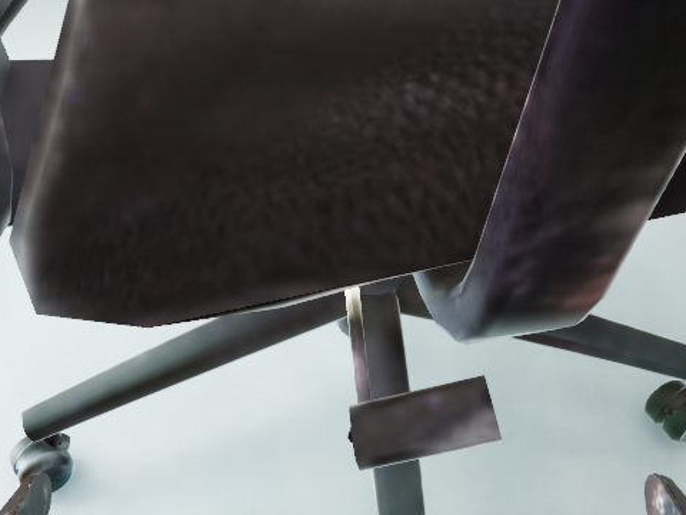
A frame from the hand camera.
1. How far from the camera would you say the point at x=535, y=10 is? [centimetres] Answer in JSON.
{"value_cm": 34.5}
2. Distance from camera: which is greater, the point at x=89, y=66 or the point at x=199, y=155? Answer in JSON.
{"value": "point at x=89, y=66"}
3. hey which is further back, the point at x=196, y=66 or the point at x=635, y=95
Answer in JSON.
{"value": "point at x=196, y=66"}
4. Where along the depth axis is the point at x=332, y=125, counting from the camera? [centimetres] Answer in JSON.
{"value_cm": 30.7}
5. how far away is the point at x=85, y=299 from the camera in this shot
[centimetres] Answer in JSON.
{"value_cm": 29.7}
